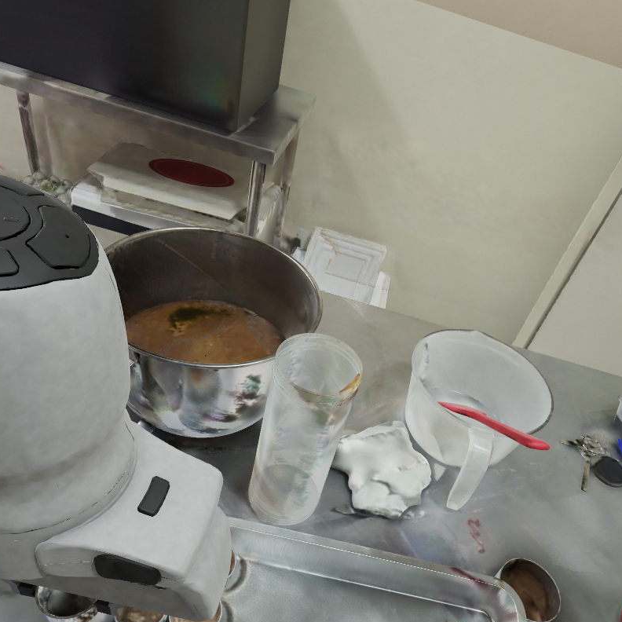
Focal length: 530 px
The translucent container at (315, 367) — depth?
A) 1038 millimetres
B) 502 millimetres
B
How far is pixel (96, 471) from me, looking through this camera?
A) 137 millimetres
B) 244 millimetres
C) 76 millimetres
B
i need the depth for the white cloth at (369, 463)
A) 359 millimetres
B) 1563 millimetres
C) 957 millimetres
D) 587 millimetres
D
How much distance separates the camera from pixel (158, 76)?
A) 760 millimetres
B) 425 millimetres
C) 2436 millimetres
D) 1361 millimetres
D
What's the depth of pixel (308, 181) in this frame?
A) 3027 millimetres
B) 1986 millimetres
B
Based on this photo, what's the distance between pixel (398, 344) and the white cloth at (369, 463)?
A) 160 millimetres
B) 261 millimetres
B
